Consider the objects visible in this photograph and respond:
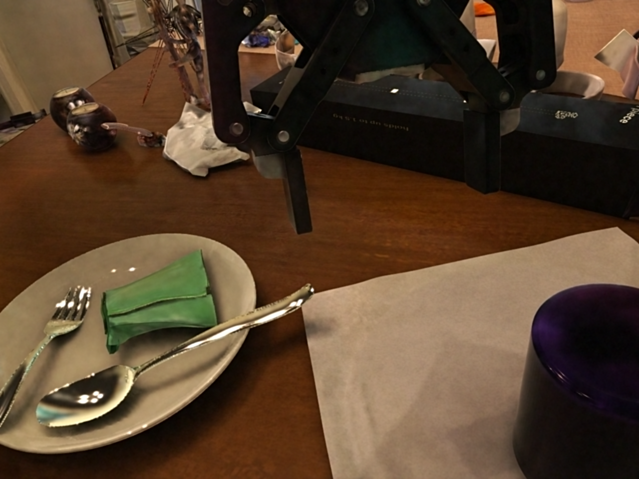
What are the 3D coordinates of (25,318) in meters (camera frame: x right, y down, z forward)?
(-0.248, 0.067, 0.438)

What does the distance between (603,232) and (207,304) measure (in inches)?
13.25

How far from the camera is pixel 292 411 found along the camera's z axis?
1.152 ft

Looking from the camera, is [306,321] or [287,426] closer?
[287,426]

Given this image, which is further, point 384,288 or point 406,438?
point 384,288

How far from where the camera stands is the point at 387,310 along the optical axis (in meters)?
0.410

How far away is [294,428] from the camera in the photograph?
13.42 inches

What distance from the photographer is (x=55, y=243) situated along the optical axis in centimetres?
55.5

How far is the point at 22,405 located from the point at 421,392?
0.284 metres

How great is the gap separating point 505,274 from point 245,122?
293 millimetres

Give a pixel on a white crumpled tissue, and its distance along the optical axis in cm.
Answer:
[187,149], 64.7 cm

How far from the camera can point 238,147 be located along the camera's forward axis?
2.215 ft

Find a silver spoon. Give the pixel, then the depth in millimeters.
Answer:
(70, 400), 369 millimeters

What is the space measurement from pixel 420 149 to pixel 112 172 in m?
0.390

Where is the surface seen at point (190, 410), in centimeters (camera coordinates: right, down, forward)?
(-9.0, 11.9, 36.4)

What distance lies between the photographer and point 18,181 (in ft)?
2.247

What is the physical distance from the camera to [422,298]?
416mm

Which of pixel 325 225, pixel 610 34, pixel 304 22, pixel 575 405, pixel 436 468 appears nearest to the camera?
pixel 304 22

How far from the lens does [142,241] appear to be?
48.9 cm

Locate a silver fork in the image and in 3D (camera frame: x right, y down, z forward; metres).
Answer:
(52, 325), at (-0.223, 0.072, 0.434)

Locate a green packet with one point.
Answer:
[160, 301]
